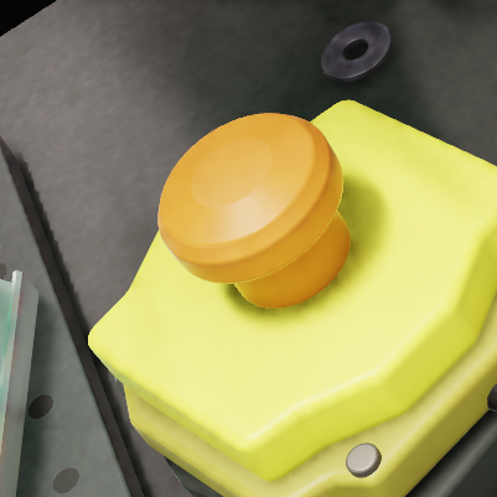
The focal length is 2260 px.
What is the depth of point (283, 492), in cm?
44.4
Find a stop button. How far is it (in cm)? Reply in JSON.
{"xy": [365, 268], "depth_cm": 45.4}
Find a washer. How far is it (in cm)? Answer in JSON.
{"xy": [342, 70], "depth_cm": 55.9}
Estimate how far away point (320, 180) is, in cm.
43.7
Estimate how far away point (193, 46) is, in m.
0.595
